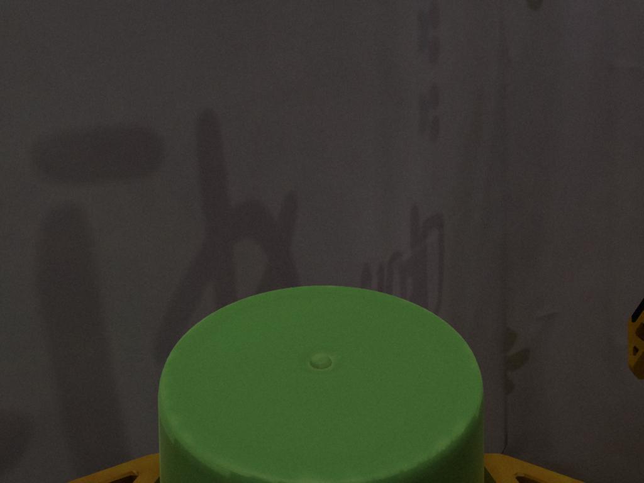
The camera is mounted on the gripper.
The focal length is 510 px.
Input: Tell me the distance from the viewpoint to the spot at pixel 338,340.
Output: 73 mm
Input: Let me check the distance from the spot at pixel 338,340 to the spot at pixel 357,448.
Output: 20 mm
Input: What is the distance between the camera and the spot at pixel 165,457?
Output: 61 mm
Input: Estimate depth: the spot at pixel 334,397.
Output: 62 mm
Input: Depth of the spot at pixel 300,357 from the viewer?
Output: 69 mm
